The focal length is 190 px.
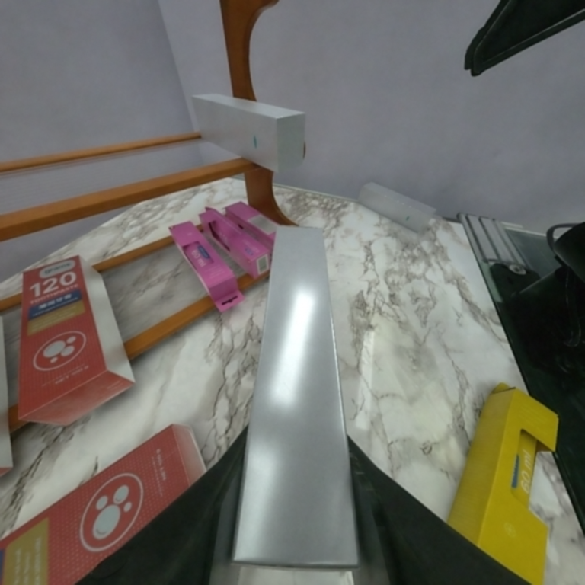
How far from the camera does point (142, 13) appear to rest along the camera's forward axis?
0.370 m

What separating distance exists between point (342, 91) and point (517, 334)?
21.40 inches

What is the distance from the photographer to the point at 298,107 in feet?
1.454

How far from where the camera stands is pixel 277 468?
66 mm

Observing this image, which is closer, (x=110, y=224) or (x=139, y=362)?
(x=139, y=362)

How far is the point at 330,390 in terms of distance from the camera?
8.2 centimetres

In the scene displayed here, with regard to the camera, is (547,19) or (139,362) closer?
(547,19)

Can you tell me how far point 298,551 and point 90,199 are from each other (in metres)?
0.246

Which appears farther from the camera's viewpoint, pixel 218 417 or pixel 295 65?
pixel 295 65

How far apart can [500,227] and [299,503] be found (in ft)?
2.207

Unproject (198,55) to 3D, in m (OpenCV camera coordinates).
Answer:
(-0.210, -0.531, 0.429)

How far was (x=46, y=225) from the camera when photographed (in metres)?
0.143

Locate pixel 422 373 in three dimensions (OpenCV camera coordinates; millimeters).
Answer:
(162, 101, 239)

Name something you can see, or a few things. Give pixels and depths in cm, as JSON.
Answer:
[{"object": "pink toothpaste box", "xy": [192, 241], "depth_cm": 29.0}, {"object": "brown wooden shelf", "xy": [59, 177], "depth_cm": 18.5}, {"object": "silver toothpaste box", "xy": [308, 504], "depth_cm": 6.1}]

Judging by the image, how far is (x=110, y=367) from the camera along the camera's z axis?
0.170 m

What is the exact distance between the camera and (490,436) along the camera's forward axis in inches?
7.26

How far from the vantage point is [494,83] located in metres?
0.338

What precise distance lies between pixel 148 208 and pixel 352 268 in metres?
0.478
